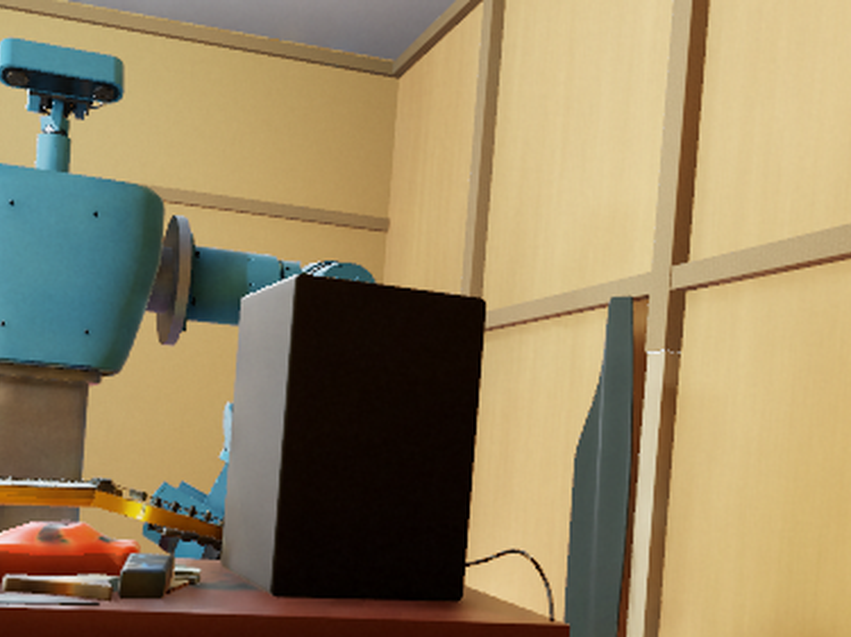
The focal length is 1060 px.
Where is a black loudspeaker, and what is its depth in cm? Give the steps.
Pixel: (321, 386)
Opposite edges: (340, 598), (365, 281)
Apparent size = sqrt((365 - 340)^2 + (598 - 281)^2) = 318 px
Actual size ≈ 24.4 cm
Distance from the camera = focal length * actual size / apparent size = 1060 * 24.4 / 318 = 81.3 cm
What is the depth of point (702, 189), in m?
2.02
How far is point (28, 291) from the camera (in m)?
1.29
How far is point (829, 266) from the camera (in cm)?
167.9
